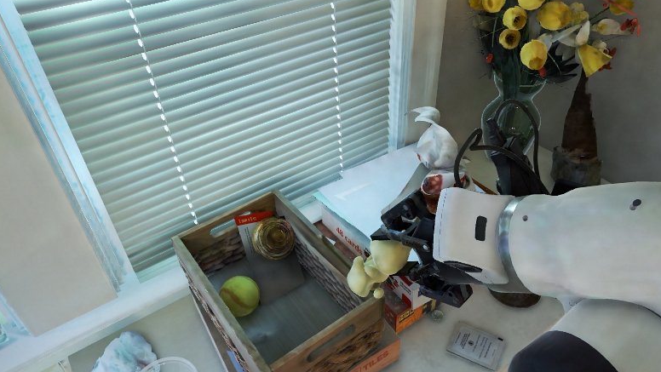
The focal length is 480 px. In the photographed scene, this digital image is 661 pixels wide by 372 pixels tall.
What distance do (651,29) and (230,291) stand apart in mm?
915

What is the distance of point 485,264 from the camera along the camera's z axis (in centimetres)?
39.8

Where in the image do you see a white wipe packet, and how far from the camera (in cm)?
(485, 344), 78.9 cm

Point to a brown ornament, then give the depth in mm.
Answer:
(579, 153), 1026 mm

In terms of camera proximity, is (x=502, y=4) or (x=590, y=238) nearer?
(x=590, y=238)

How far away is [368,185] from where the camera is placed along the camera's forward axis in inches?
37.51

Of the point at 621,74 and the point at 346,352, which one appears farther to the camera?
the point at 621,74

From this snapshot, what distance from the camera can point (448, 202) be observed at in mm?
405

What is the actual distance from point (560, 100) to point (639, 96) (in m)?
0.182

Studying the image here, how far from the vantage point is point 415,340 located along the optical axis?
0.809 m

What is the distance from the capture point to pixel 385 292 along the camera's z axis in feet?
2.692

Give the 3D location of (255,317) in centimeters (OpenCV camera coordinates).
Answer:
(-12.0, 21.0, 78.0)

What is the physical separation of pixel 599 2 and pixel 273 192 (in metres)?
0.768

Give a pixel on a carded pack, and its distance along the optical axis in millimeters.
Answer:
(273, 264), 815 millimeters

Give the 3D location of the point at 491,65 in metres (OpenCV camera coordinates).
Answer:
(0.362, -0.268, 1.060)

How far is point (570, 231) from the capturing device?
347mm

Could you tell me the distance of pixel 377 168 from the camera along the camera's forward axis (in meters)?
0.991

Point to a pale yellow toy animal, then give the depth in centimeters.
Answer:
(360, 281), 59.1 centimeters

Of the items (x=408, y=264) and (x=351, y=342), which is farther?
(x=351, y=342)

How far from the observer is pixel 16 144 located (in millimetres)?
619

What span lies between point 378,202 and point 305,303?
0.781ft
